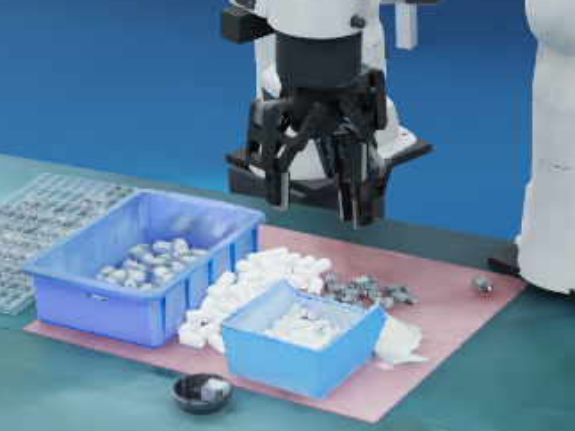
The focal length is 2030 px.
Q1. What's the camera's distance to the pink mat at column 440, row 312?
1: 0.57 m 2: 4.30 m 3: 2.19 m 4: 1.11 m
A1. 3

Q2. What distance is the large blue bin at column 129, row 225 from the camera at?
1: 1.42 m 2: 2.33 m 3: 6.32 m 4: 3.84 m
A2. 2

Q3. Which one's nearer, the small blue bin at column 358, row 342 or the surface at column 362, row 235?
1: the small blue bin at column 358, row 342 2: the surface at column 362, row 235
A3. 1

